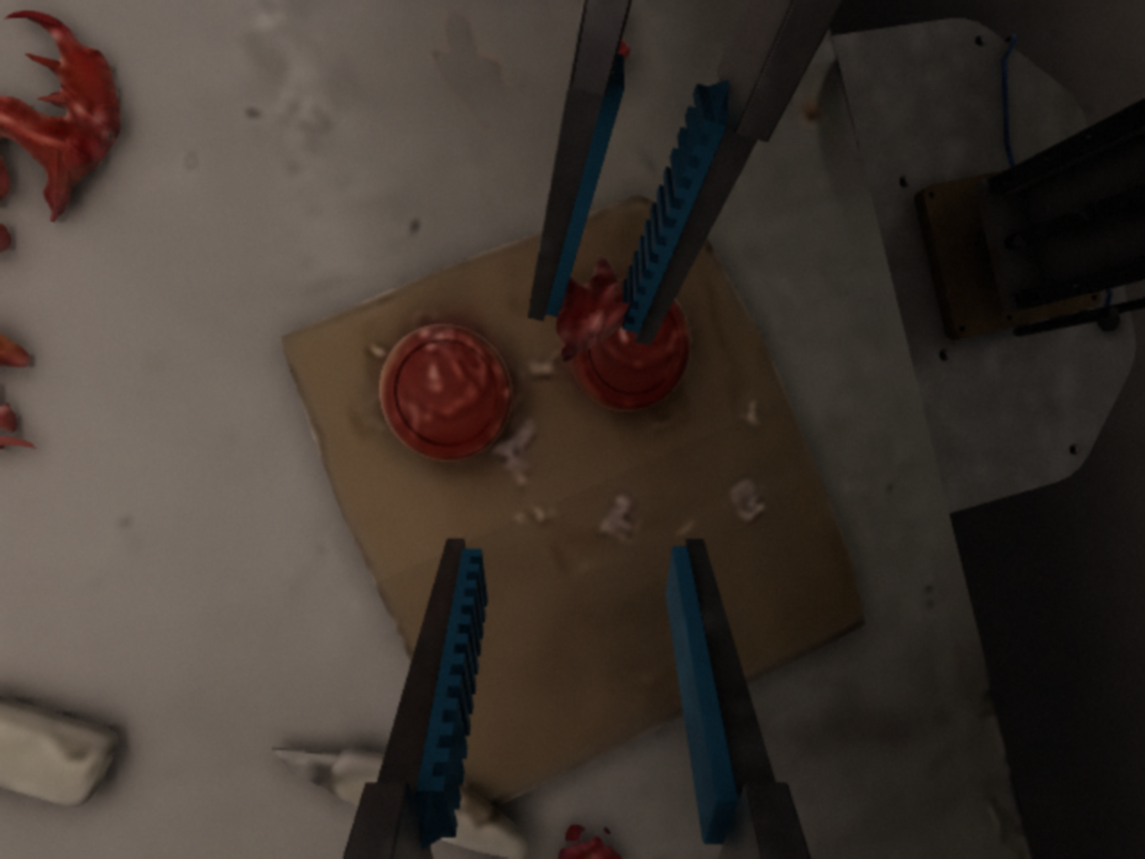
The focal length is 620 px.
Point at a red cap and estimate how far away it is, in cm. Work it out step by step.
Location: (458, 399)
Edges: (384, 361), (505, 422)
Apparent span = sqrt((505 - 384)^2 + (422 - 361)^2) = 136 px
True span ≈ 4.0 cm
Depth = focal length * true span / apparent span = 620 * 4.0 / 136 = 18.2 cm
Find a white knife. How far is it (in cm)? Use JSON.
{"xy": [43, 743], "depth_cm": 17.3}
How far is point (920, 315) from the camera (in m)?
0.674
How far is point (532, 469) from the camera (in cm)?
20.1
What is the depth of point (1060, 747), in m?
1.144
